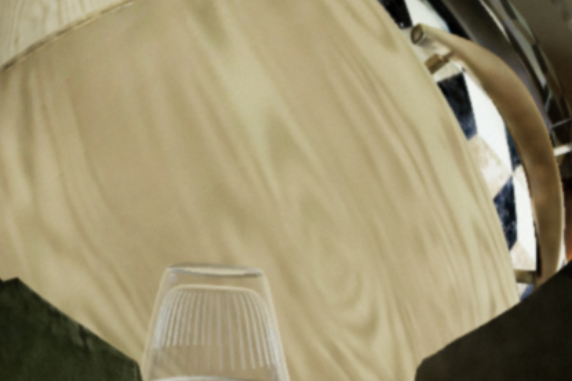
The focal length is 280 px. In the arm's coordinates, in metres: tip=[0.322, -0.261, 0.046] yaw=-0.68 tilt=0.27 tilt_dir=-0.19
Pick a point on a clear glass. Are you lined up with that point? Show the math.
Clear glass: pixel (192, 358)
Where the gripper would land: (248, 319)
Offset right in the image ≈ -0.026 m
Offset up in the image ≈ -0.015 m
Image right, in the arm's axes = (cos(yaw), sin(yaw)) = (cos(-0.68), sin(-0.68)) = (0.778, -0.629)
Image up, in the arm's axes = (-sin(yaw), cos(yaw)) = (0.629, 0.778)
Move = offset right × image right + offset up × image up = -0.026 × (0.778, -0.629) + (-0.015) × (0.629, 0.778) = (-0.030, 0.005) m
New position = tip + move = (0.322, -0.261) + (-0.030, 0.005) = (0.292, -0.256) m
Length of the move = √((-0.030)² + 0.005²) = 0.030 m
Lined up (within 0.02 m)? 0.030 ≥ 0.02, so no
